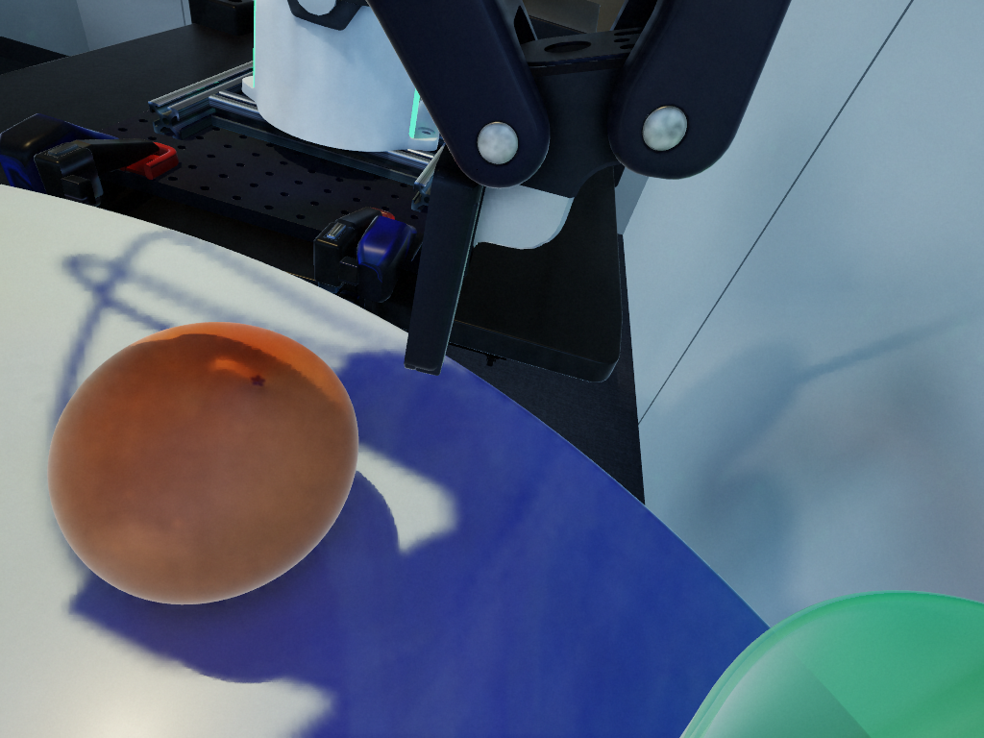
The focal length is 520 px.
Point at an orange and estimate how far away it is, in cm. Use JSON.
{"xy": [169, 430], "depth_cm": 10.2}
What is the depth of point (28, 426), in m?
0.167
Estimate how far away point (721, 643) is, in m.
0.167
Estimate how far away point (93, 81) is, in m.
0.513
